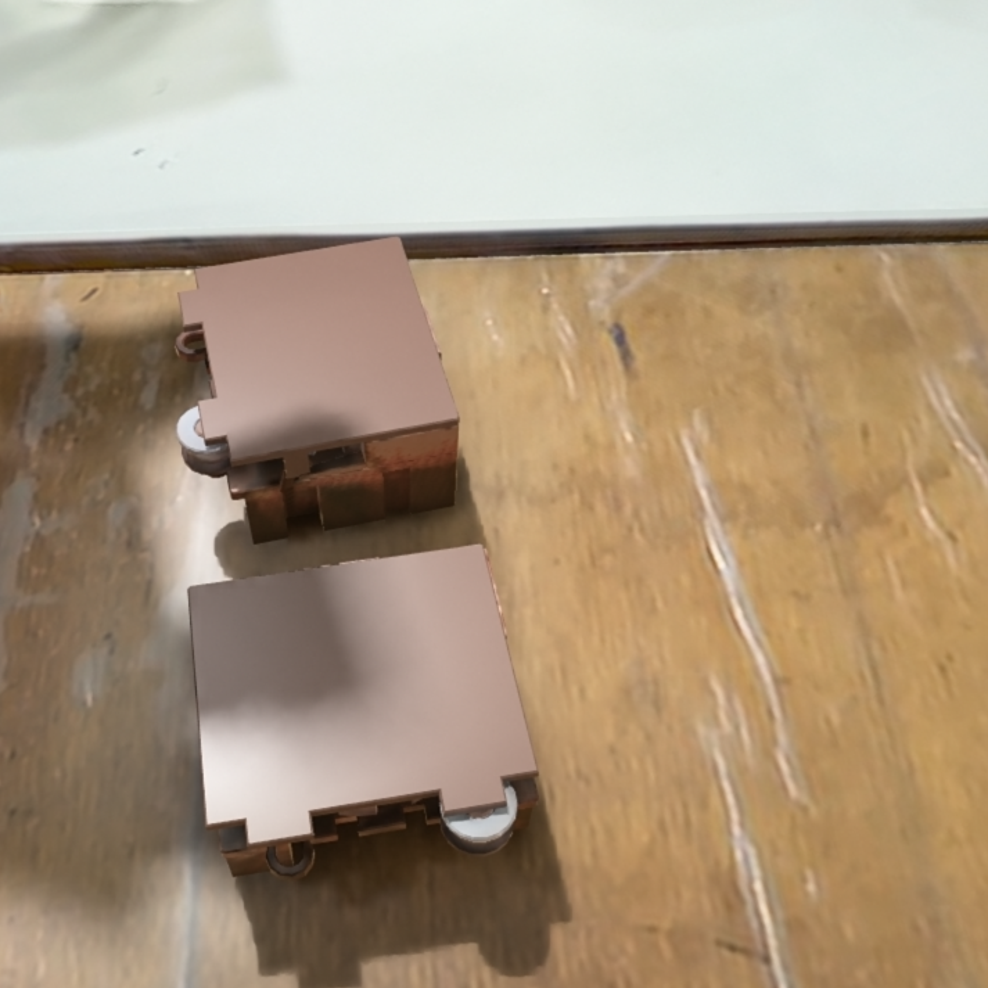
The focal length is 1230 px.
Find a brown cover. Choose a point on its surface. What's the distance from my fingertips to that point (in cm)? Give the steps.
Where the fingertips would meet: pixel (497, 726), depth ≈ 8.3 cm
Brown cover: pixel (276, 349), depth ≈ 26.6 cm
Forward = object depth − fingertip depth = 26.6 − 8.3 = 18.3 cm
Right of the fingertips ≈ -3.7 cm
Down from the fingertips ≈ -5.3 cm
Distance = √(forward² + right² + down²) = √(18.3² + (-3.7)² + (-5.3)²) = 19.4 cm
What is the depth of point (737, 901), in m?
0.230
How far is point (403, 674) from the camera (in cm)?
22.1
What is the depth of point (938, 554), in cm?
27.4
